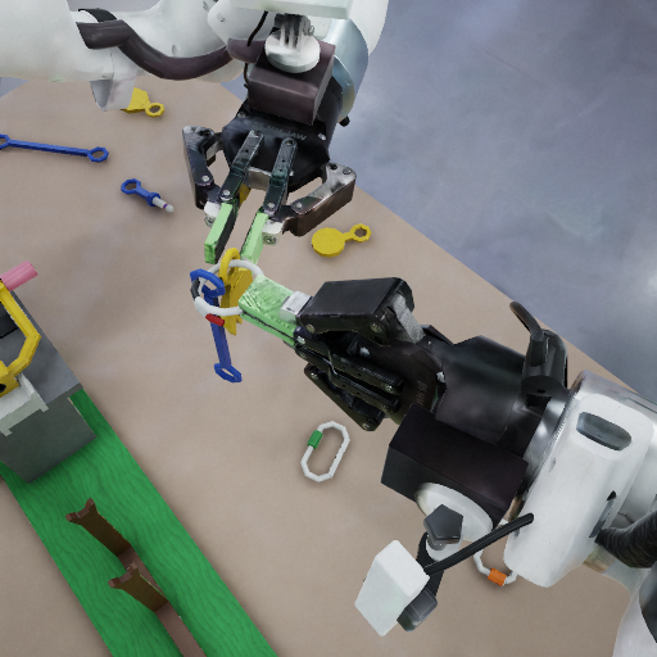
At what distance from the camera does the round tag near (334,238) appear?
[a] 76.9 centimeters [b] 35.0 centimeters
[a] 76.9 centimeters
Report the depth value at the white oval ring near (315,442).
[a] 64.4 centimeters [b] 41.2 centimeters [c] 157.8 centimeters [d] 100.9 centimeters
[a] 64.4 centimeters
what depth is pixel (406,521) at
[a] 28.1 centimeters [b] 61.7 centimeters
[b] 61.7 centimeters
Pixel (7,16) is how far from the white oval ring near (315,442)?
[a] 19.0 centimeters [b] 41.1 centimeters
[b] 41.1 centimeters
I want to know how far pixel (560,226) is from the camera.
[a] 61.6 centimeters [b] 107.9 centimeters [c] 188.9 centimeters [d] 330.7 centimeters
[c] 188.9 centimeters
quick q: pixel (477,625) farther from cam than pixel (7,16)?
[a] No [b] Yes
[b] Yes
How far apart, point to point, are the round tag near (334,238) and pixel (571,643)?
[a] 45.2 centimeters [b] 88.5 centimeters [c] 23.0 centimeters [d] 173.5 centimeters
[a] 45.2 centimeters
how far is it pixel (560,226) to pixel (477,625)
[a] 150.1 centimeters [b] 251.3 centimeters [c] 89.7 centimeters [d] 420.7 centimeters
[a] 150.1 centimeters
